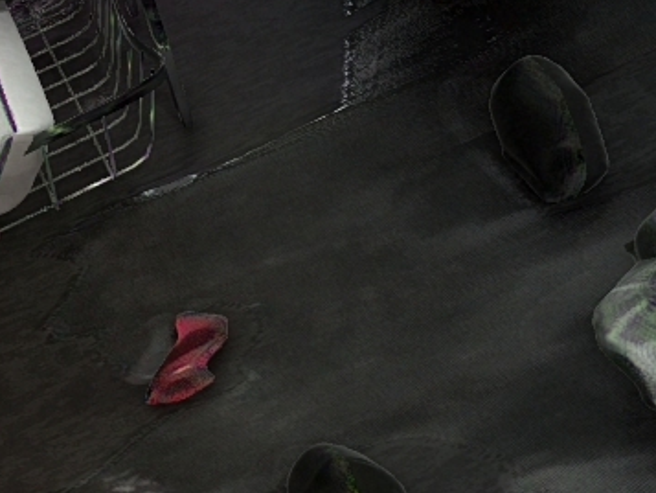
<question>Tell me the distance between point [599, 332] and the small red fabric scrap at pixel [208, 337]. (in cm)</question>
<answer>Around 22.2 cm</answer>
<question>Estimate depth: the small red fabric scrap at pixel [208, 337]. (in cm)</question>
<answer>Around 96.4 cm</answer>
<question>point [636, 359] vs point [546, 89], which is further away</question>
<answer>Point [546, 89]</answer>
